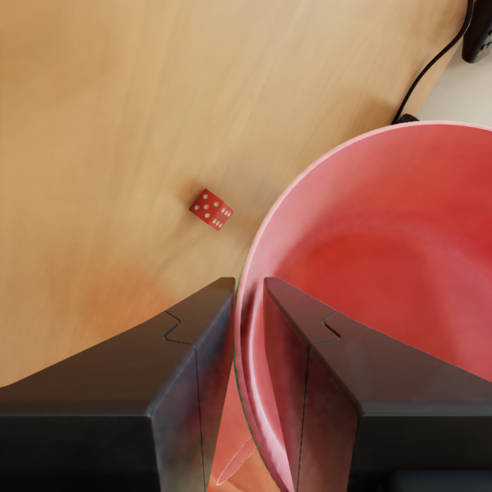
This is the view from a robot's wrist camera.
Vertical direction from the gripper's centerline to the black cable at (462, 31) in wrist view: up
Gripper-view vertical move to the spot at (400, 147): up
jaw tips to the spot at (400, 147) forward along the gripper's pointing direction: 1 inch
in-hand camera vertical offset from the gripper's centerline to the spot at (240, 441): 7 inches down
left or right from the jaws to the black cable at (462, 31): right
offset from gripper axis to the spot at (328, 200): 1 inch right / 1 inch up
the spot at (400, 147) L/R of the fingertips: right
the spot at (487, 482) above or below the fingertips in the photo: below
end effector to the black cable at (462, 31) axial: 10 inches
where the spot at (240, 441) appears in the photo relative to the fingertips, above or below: below
